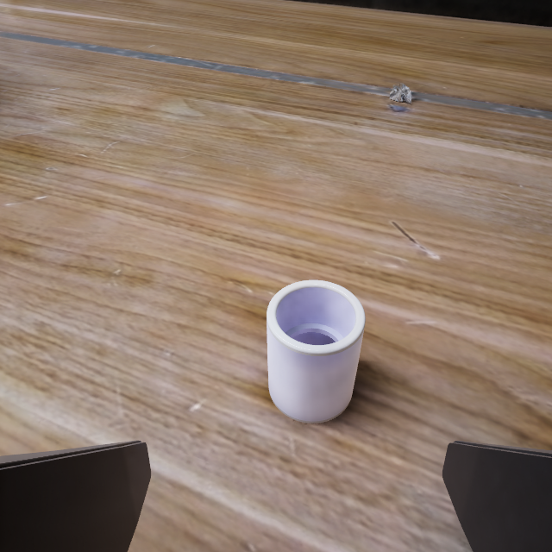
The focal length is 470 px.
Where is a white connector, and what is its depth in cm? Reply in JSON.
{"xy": [317, 319], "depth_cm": 18.3}
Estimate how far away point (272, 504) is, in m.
0.157
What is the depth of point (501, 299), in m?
0.226
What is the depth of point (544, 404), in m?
0.184
